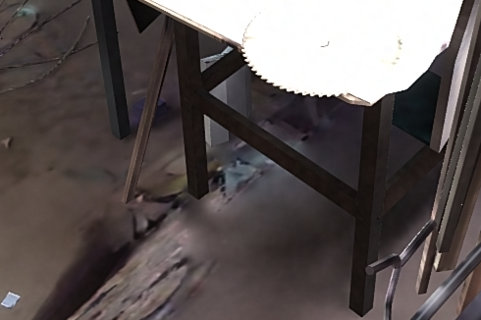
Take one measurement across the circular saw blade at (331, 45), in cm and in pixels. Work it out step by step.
Actual size ≈ 29.8 cm
Endpoints: (241, 45), (402, 45)
Size in pixels = 402 − 241 = 161 px
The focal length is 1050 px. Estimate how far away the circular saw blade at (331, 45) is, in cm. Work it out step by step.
Depth = focal length × actual size ÷ size in pixels = 1050 × 29.8 ÷ 161 = 194.3 cm
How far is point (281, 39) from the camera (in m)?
1.99
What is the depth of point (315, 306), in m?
2.67
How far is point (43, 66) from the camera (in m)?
3.53
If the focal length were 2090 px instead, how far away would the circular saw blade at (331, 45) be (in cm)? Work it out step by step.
Depth = focal length × actual size ÷ size in pixels = 2090 × 29.8 ÷ 161 = 386.8 cm
